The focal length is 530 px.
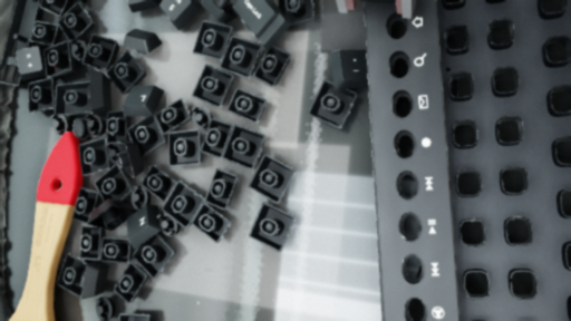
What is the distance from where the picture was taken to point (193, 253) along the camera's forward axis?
0.864 ft

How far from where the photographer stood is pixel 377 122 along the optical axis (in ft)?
0.706

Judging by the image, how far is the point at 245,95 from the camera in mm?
260

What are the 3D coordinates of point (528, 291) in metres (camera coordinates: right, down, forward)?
(0.096, 0.052, 0.211)

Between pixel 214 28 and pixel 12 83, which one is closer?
pixel 214 28

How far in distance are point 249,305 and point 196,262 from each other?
0.113 feet

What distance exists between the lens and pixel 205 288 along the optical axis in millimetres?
259

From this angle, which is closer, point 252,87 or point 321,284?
point 321,284

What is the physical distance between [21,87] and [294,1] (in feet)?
0.575

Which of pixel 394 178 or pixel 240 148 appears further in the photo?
pixel 240 148

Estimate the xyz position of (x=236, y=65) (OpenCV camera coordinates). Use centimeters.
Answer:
(-2.4, -4.7, 26.1)

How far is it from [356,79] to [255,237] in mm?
85

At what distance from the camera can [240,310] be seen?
0.251 metres

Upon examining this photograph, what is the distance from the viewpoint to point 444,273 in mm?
202

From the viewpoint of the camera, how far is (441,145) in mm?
207

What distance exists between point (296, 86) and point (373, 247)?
3.30 inches

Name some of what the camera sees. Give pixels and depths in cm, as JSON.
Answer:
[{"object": "paint brush", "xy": [68, 167], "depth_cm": 28.2}, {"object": "small black keyboard component", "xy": [165, 222], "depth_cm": 26.0}]

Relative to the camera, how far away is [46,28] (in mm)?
299
